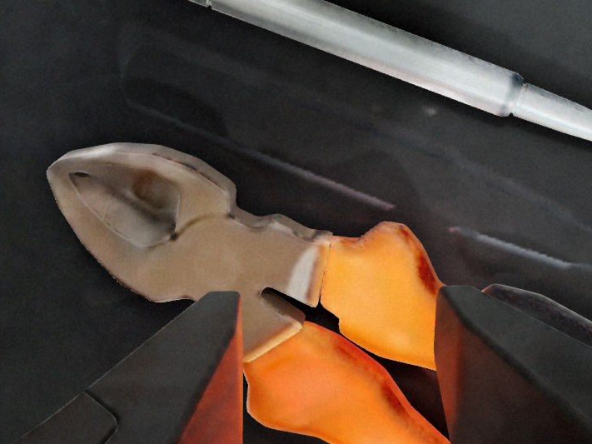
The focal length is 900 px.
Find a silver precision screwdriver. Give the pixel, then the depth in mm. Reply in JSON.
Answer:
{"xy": [281, 16], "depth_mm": 169}

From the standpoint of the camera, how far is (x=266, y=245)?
6.91 inches

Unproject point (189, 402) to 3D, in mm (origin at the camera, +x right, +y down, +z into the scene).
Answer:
(-9, 15, 77)

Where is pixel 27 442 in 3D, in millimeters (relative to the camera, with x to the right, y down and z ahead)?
(-21, 17, 70)

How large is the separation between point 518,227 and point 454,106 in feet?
0.093

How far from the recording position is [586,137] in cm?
17.5

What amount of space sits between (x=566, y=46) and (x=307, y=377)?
0.270 feet

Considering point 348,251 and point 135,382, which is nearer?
point 135,382

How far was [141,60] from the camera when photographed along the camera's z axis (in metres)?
0.181

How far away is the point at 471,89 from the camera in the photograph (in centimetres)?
17.1

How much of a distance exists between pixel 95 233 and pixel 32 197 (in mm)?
21

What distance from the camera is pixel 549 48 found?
6.99 inches

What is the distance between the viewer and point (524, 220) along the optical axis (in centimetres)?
18.5

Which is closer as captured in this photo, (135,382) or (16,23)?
(135,382)

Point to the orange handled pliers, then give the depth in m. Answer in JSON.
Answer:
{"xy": [109, 199], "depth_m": 0.179}

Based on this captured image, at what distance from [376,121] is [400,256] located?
29mm

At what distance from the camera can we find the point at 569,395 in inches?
3.05

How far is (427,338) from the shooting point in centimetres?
17.5
